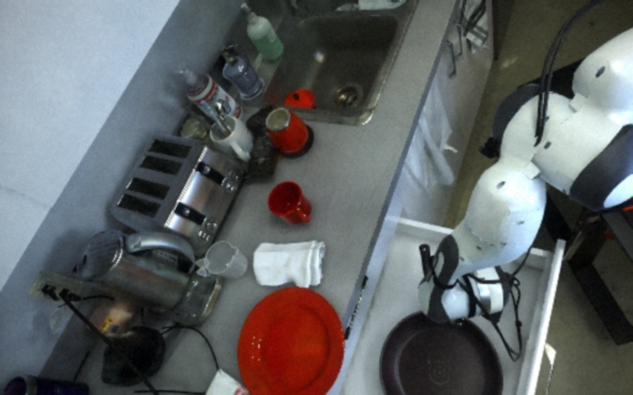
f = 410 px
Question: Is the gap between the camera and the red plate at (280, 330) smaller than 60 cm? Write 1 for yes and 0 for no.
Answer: 0

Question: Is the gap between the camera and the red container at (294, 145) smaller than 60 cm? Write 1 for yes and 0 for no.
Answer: 0

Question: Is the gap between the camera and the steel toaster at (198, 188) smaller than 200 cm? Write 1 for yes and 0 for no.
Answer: 1

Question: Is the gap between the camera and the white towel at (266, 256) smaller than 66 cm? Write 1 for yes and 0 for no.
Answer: 0

